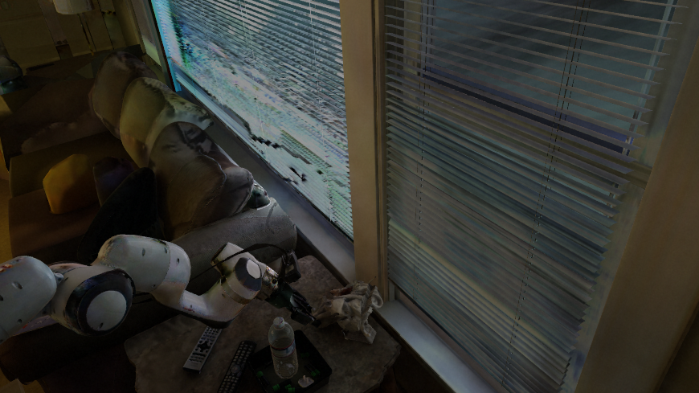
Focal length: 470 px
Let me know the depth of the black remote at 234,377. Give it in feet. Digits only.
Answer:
4.0
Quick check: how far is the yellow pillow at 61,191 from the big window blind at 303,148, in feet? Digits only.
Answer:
3.8
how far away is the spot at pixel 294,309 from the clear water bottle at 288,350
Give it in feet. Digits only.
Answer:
0.4
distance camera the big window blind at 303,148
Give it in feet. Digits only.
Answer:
5.5
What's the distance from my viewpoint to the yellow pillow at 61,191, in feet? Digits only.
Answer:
6.6
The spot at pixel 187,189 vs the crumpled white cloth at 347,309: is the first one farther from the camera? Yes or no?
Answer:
yes
